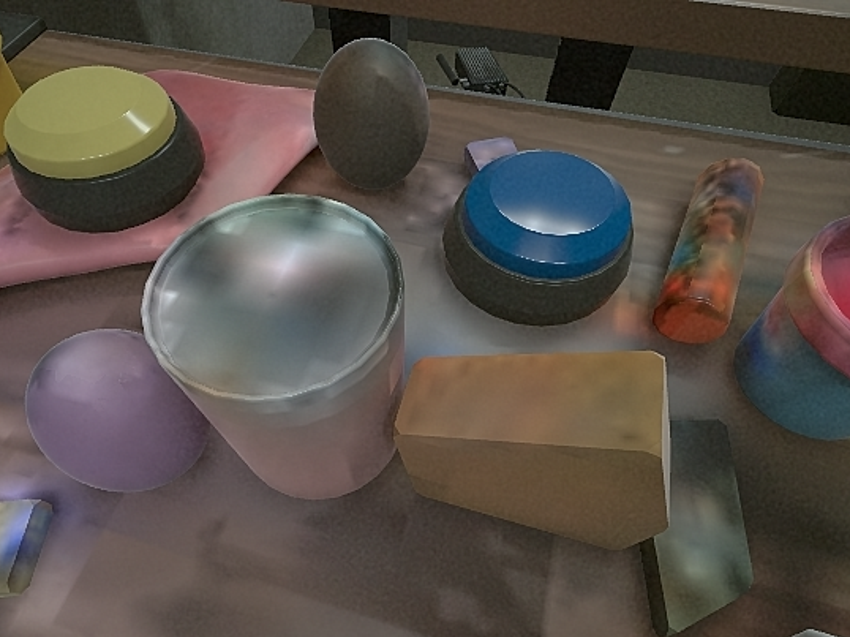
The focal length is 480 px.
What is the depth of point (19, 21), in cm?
33.2
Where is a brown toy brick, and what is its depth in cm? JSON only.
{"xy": [572, 437], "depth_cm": 10.7}
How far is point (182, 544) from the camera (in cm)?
16.9
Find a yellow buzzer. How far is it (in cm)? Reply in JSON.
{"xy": [100, 166], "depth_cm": 19.5}
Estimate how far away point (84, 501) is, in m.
0.178
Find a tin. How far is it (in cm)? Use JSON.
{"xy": [307, 331], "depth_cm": 11.5}
